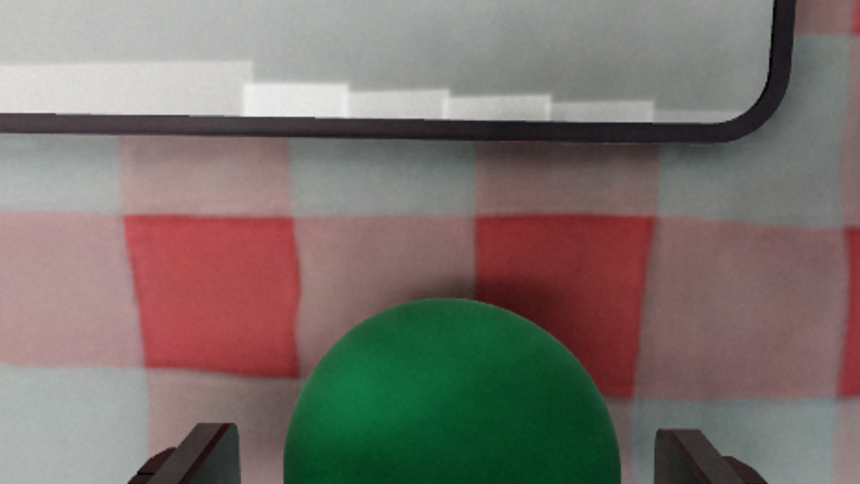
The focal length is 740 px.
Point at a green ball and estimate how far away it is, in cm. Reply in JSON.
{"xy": [397, 427], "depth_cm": 11.8}
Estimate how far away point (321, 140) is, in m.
0.17
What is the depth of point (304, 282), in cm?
17.2
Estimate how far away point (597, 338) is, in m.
0.17
